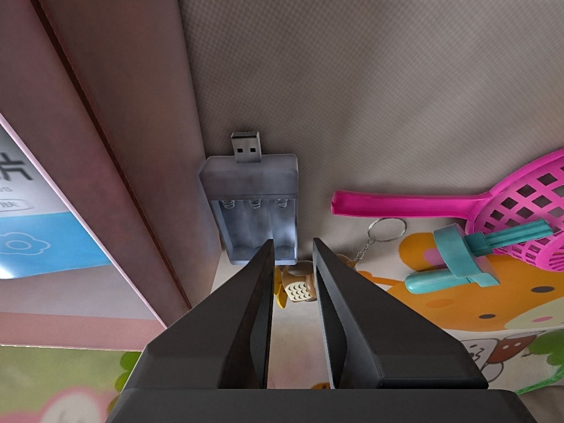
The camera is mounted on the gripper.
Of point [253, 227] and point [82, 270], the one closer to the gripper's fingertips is point [253, 227].
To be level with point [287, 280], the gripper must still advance 19 mm.
